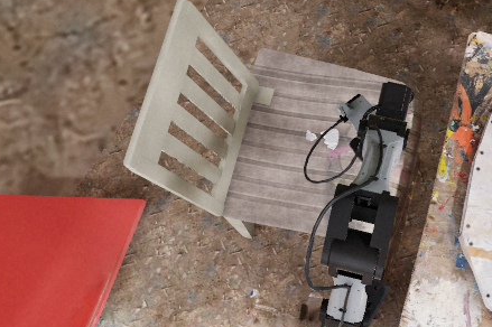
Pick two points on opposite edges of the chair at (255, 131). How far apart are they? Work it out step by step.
Physical size ≈ 42.2 cm
Edge pixels: (222, 216), (286, 53)
Size in pixels = sqrt((286 - 222)^2 + (216 - 53)^2) = 175 px
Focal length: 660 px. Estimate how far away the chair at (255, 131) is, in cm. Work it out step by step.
Depth = focal length * physical size / size in pixels = 660 * 42.2 / 175 = 159.2 cm
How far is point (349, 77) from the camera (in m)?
1.575
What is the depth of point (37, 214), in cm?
182.8
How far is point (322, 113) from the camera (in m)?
1.572
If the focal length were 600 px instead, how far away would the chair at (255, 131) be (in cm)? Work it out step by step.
Depth = focal length * physical size / size in pixels = 600 * 42.2 / 175 = 144.7 cm
